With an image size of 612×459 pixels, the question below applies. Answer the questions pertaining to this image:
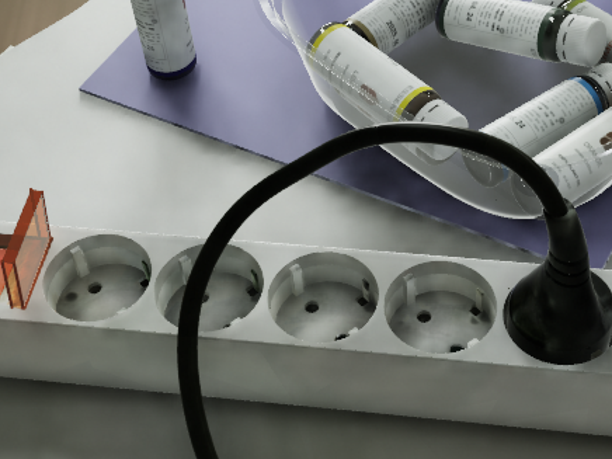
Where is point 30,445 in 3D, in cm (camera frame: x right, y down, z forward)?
(-10.1, 7.9, 45.6)

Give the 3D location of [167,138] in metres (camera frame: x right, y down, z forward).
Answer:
(-0.062, -0.041, 0.551)

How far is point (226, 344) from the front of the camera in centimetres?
43.0

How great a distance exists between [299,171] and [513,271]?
8.8cm

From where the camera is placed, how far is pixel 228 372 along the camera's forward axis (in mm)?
445

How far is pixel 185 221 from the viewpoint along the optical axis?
1.701 feet

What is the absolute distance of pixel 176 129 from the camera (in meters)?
0.554

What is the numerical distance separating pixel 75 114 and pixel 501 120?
0.653 feet

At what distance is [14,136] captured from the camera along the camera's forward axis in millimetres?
560

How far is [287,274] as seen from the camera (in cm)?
45.1

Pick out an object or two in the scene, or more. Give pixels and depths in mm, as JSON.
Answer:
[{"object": "black power cord", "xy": [472, 141], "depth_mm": 382}, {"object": "white bottle", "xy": [159, 3], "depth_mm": 533}, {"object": "white power strip", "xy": [264, 336], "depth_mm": 428}]

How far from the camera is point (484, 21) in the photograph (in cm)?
53.8

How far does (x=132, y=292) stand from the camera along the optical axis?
46.7 centimetres
